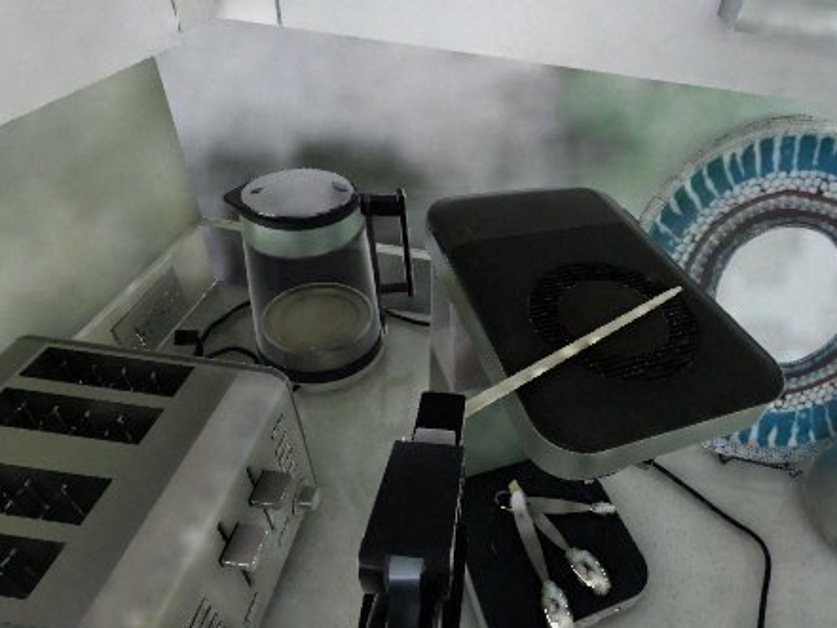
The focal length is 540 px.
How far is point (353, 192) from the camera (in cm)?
62.5
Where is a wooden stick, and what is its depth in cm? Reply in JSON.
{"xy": [496, 391], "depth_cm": 28.8}
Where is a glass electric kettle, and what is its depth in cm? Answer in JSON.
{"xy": [291, 219], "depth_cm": 57.2}
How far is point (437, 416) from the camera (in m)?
0.244
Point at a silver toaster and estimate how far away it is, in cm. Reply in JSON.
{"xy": [12, 524], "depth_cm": 35.9}
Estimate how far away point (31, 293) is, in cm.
54.7
